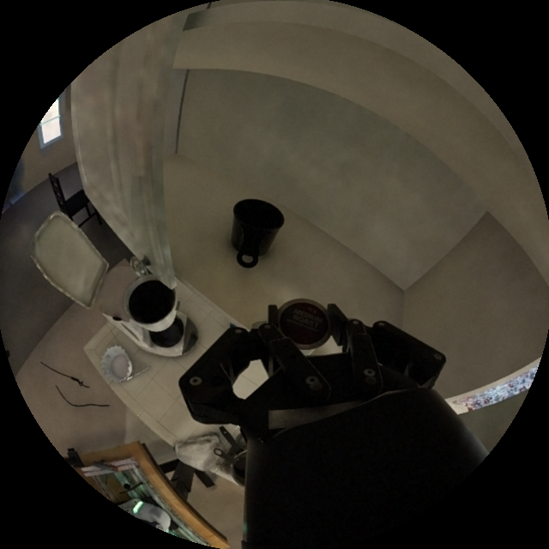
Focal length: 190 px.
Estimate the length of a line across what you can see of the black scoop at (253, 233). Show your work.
Actual span: about 6.7 cm
Edges: (232, 222), (272, 243)
Span in pixels = sqrt((272 - 232)^2 + (243 - 222)^2) = 45 px
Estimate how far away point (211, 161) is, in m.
0.43
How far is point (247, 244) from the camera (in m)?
0.23
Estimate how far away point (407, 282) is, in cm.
36.8
